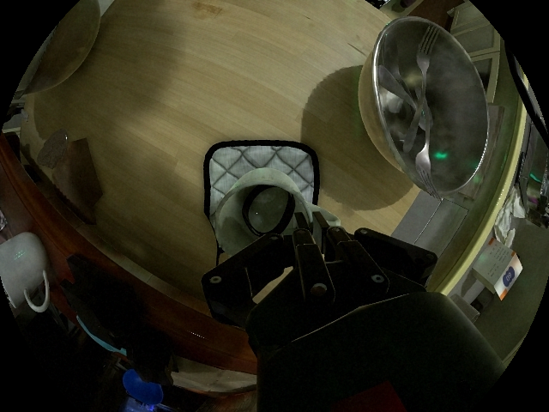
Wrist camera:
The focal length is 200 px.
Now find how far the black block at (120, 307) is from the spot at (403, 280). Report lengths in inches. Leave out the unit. 9.4
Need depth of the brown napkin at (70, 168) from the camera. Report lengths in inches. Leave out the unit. 9.8
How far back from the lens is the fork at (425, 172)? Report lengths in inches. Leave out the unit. 7.0
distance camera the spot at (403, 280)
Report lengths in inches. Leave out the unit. 2.9
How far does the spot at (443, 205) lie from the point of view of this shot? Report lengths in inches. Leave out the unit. 22.3
